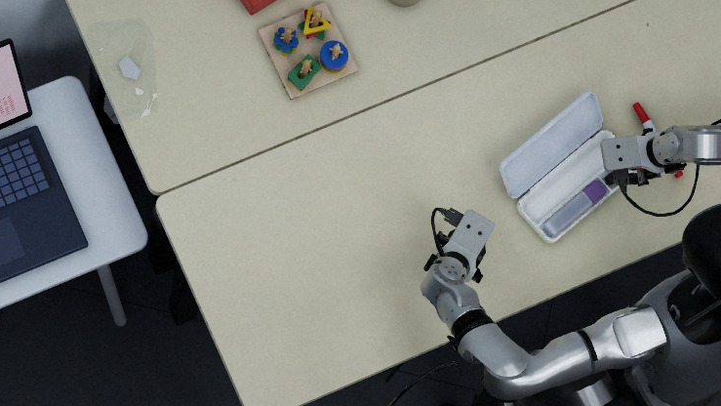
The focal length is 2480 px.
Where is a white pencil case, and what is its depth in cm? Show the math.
Location: (581, 169)
Opposite edges: (518, 210), (611, 132)
Size in the image = √((611 - 518)² + (210 - 132)²) = 121 px
Actual size ≈ 20.3 cm
Distance from the camera = focal length × actual size / size in the image = 2480 × 20.3 / 121 = 416.1 cm
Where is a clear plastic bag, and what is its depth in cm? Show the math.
Location: (118, 40)
Opposite edges: (112, 20), (141, 116)
Size in the image = √((141 - 112)² + (116 - 20)²) = 100 px
Actual size ≈ 16.8 cm
Distance from the camera = focal length × actual size / size in the image = 2480 × 16.8 / 100 = 416.6 cm
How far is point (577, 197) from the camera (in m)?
3.925
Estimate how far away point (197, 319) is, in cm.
465.0
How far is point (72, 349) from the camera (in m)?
4.621
